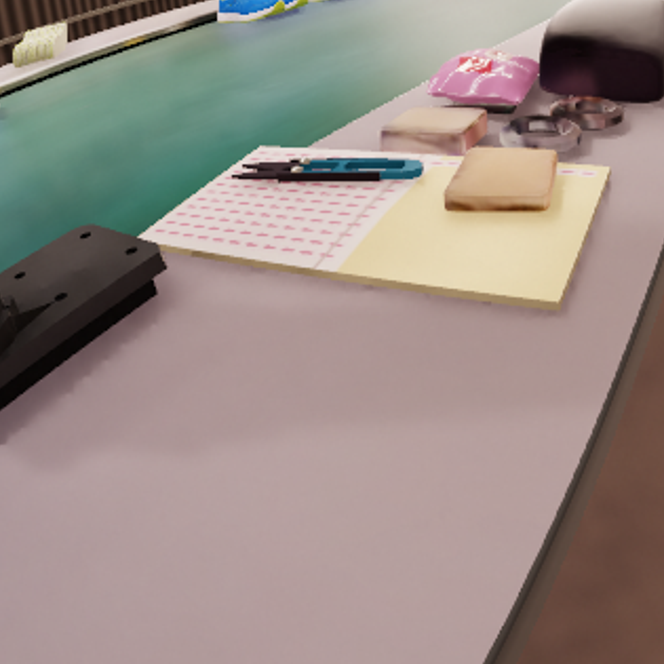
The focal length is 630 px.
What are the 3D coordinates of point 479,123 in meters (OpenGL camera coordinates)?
(0.087, 0.124, -0.355)

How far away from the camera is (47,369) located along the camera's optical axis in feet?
0.780

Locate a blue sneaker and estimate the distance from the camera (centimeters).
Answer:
(247, 3), 112.8 centimeters

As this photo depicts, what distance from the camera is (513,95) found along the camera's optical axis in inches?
15.05

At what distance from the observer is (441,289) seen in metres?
0.238

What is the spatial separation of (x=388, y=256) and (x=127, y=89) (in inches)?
25.64

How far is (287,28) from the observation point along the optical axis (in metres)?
0.996

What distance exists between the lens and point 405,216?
0.943 ft

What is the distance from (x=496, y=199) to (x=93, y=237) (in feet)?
0.627

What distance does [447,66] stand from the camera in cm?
42.4

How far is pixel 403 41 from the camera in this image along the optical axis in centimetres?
76.9

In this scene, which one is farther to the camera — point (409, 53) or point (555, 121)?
point (409, 53)

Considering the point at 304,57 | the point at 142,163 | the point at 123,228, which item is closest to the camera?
the point at 123,228

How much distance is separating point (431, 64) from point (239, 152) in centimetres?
28.4

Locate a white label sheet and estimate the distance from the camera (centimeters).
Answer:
(226, 216), 32.0 centimeters

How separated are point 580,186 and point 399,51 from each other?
0.508 meters

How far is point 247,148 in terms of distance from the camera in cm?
48.5

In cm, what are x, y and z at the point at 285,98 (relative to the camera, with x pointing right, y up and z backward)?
(-5.1, 22.9, -59.9)

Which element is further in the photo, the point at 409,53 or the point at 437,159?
the point at 409,53

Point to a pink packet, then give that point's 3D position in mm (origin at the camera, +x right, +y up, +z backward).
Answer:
(502, 83), at (112, 165, -386)

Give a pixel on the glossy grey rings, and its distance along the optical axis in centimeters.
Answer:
[606,108], 36.5 centimeters

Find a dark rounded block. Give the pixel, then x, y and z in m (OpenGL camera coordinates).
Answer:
[612, 57], at (0.188, 0.185, -0.370)

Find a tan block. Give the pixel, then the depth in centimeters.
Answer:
(435, 123), 35.4 centimeters
